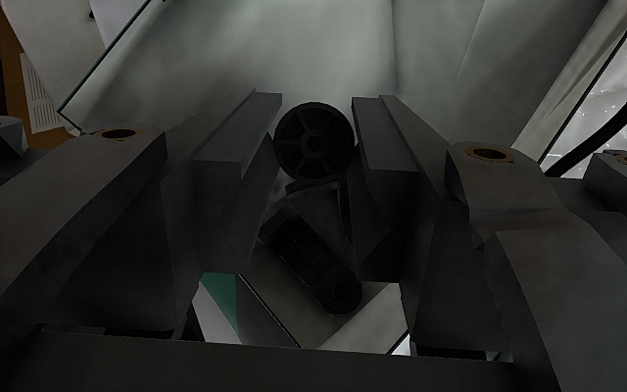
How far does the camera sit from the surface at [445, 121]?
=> 0.273m
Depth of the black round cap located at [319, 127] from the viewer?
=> 0.115m
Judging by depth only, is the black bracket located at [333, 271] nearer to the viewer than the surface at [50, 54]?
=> yes
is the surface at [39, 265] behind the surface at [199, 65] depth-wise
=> no
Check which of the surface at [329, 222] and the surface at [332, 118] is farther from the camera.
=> the surface at [329, 222]
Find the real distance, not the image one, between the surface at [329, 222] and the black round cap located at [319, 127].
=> 0.210m
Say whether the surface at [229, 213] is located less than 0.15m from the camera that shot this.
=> yes
